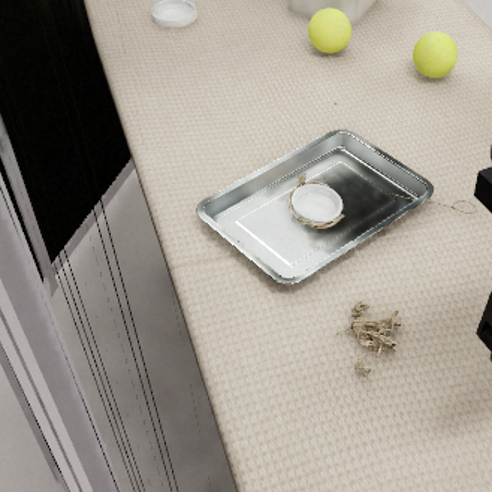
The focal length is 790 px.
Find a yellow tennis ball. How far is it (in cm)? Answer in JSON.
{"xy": [329, 32], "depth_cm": 120.3}
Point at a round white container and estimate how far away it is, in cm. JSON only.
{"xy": [320, 205], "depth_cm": 99.0}
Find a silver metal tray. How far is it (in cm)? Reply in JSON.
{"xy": [367, 210], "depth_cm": 99.4}
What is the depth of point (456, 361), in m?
0.836
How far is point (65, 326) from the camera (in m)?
1.706
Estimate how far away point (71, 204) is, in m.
1.774
